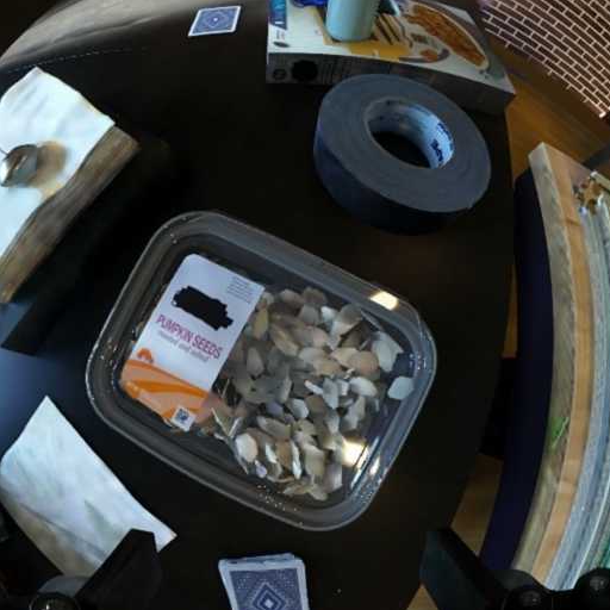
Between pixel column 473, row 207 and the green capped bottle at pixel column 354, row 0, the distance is 22.9 centimeters.
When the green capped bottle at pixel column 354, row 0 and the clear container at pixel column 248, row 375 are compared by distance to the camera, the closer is the clear container.
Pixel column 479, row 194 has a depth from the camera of 22.0 centimeters.
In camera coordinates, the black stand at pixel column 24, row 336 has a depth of 18.9 centimeters.
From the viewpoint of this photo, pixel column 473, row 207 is 27.2 centimeters away.
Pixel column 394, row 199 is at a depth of 21.1 centimeters.
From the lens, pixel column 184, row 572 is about 18.8 centimeters away.
